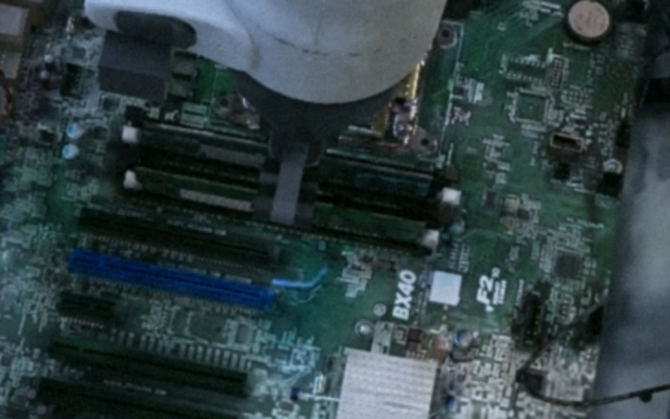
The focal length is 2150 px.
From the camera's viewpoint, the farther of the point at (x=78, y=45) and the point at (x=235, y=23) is the point at (x=78, y=45).
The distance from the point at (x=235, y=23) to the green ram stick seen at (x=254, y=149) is 21 cm.
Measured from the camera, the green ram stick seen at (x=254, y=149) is 97 cm away.
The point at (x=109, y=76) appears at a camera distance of 80 cm.
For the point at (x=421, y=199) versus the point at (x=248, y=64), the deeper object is the point at (x=421, y=199).
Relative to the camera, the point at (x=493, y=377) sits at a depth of 97 cm.
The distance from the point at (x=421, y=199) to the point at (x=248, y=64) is 23 cm.
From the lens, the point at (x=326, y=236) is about 99 cm away.
